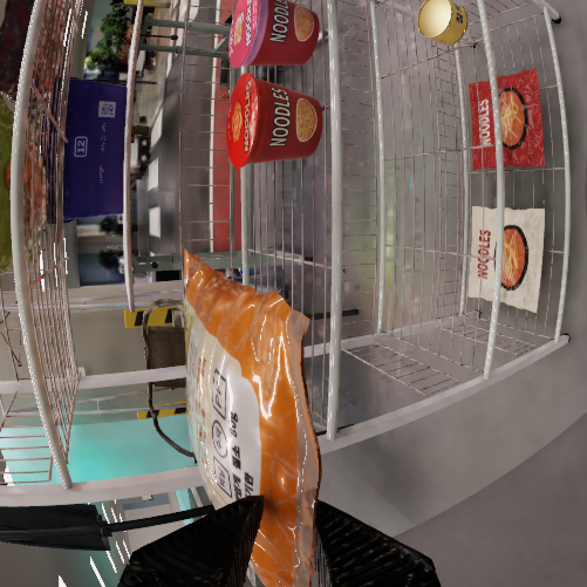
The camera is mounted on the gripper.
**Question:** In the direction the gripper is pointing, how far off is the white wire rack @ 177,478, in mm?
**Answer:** 155 mm

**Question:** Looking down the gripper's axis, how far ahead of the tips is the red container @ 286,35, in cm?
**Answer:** 23.8 cm

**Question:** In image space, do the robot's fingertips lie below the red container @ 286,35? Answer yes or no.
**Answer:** yes

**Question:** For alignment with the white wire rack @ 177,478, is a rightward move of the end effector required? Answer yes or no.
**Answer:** no

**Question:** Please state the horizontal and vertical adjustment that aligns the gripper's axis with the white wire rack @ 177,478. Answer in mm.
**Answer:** left 96 mm, down 124 mm

